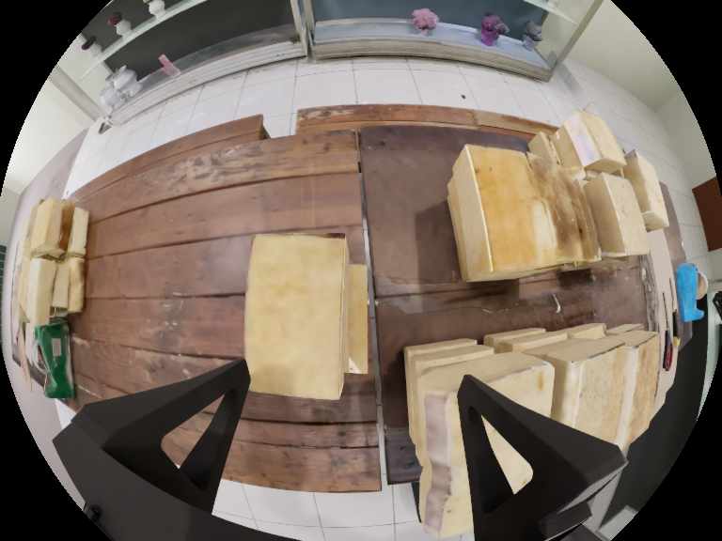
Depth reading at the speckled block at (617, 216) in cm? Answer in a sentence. The distance between the camera and the speckled block at (617, 216) comes out to 21.8 cm.
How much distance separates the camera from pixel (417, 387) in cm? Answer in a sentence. The z-distance from the camera to pixel (417, 387) is 17.2 cm.
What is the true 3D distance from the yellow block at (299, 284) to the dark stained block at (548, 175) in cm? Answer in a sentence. The estimated distance from the dark stained block at (548, 175) to the yellow block at (299, 284) is 29.4 cm.
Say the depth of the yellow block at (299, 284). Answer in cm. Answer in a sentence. In camera coordinates, the yellow block at (299, 284) has a depth of 20.1 cm.
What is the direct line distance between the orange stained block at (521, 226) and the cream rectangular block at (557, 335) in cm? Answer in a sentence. Going straight from the orange stained block at (521, 226) to the cream rectangular block at (557, 335) covers 15.3 cm.
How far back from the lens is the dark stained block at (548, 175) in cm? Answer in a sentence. Judging by eye, the dark stained block at (548, 175) is 22.3 cm from the camera.
